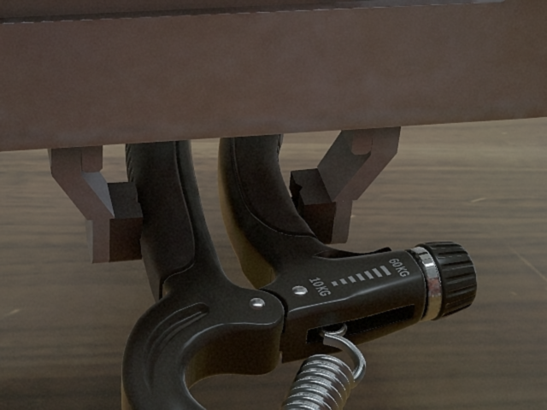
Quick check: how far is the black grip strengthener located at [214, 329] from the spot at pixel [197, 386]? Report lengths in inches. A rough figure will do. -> around 3 inches
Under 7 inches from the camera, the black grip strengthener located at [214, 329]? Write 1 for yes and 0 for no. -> 0
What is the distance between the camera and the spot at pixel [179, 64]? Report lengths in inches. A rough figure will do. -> around 14 inches
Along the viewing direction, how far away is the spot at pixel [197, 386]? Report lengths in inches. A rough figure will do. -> around 17 inches
